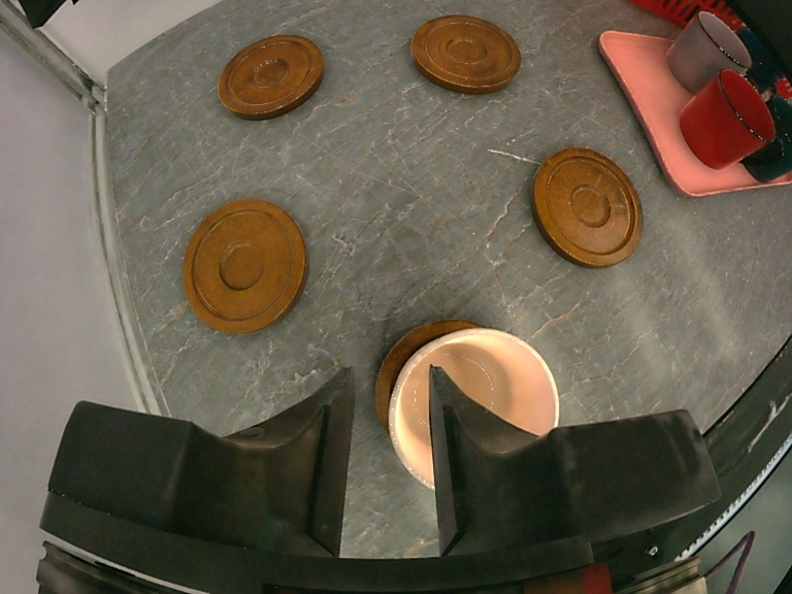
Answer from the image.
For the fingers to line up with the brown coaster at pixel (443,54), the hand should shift 55 mm right.
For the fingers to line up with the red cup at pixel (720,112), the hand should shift 320 mm right.
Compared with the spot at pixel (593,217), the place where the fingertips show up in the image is lower.
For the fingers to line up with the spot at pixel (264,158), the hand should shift 109 mm left.
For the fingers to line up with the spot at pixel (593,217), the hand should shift 175 mm right.
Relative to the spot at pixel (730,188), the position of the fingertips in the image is lower.
